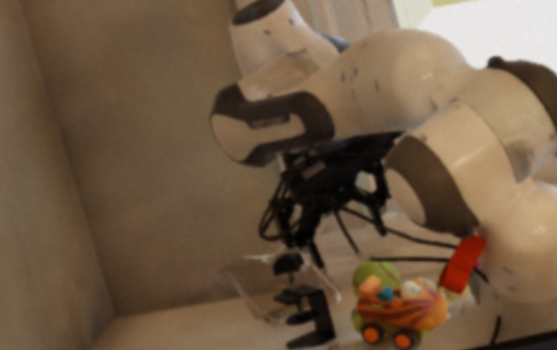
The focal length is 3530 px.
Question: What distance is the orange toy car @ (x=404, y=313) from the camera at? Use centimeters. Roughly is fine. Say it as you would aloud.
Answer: Four hundred forty-six centimetres

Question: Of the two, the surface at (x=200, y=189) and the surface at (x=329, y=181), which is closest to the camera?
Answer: The surface at (x=329, y=181)

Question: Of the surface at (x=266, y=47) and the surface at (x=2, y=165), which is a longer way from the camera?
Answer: The surface at (x=2, y=165)

